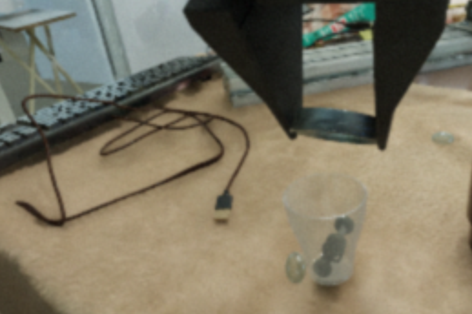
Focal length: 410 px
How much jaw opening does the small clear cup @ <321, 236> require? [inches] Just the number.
1.6
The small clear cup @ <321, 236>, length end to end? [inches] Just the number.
2.8
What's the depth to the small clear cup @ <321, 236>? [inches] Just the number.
9.3
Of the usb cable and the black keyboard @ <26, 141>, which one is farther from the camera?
black keyboard
